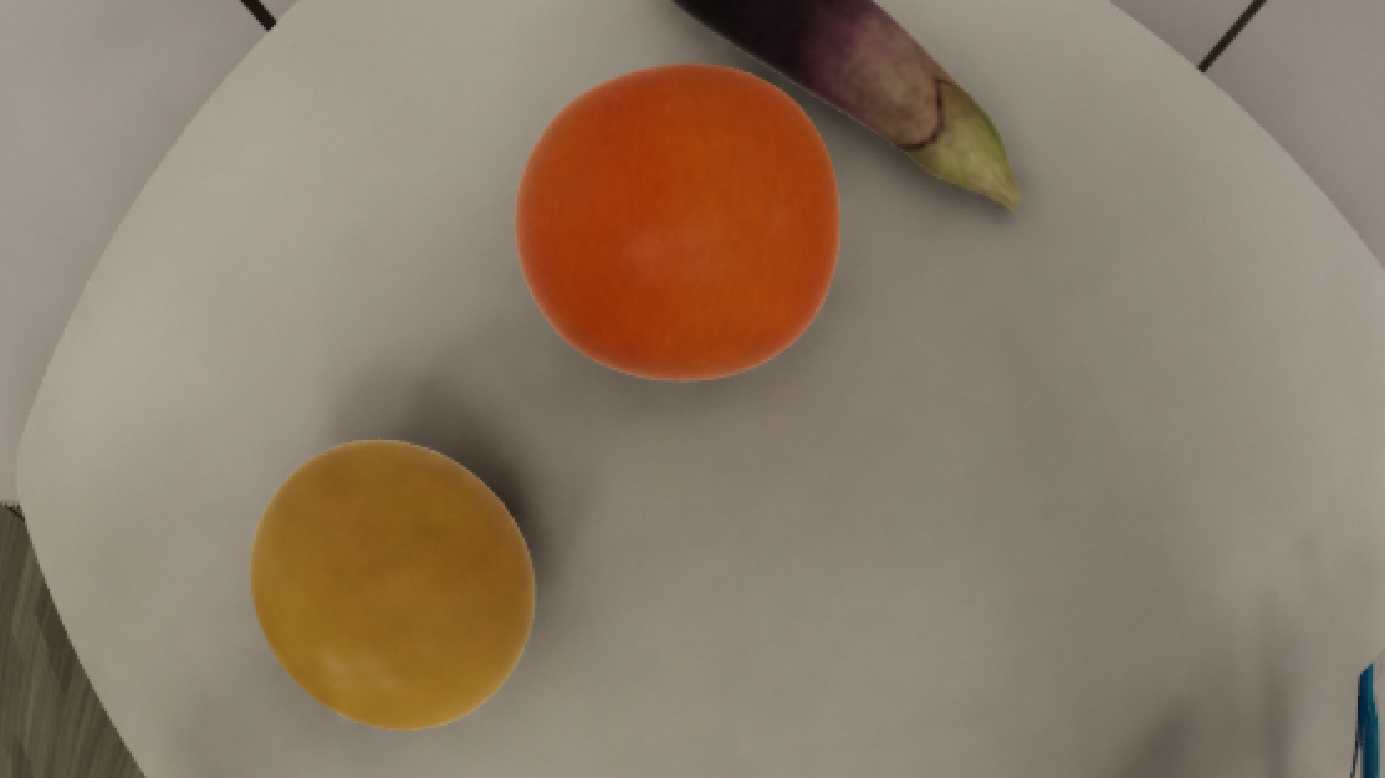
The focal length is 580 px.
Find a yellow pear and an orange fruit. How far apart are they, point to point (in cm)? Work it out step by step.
Yellow pear: pixel (364, 595), depth ≈ 9.1 cm
Orange fruit: pixel (667, 167), depth ≈ 10.1 cm
Offset across the image ≈ 9.9 cm
Depth offset = 10.1 - 9.1 = 1.0 cm
Total distance = √(offset across the image² + depth offset²) = √(9.9² + 1.0²) = 10.0 cm
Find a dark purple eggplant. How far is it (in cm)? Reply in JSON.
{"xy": [826, 11], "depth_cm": 15.6}
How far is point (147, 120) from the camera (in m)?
0.199
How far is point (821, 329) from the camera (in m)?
0.170
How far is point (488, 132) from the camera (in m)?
0.196
